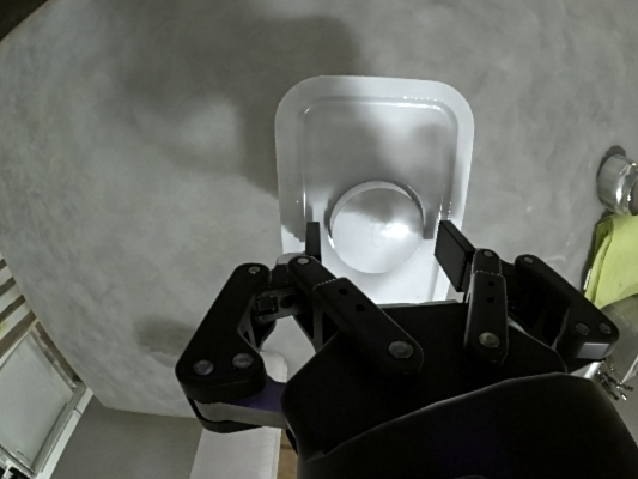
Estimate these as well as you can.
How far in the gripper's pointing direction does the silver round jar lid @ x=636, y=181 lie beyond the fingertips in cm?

10.7 cm

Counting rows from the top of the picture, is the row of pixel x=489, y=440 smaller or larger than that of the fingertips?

larger

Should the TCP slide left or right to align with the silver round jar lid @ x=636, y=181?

right

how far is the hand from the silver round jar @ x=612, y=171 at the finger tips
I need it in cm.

38.7 cm

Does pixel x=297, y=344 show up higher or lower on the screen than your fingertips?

lower

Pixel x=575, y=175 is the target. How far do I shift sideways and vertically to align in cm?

right by 30.6 cm; up by 0.9 cm

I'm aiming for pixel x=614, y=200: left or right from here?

right

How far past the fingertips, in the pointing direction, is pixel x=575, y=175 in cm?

16.6 cm

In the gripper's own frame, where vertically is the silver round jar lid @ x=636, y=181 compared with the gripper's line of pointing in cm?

up by 2.8 cm

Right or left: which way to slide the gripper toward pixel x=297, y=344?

left

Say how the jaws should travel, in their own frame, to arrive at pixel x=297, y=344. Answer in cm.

left by 6.1 cm; down by 25.5 cm; forward by 16.6 cm

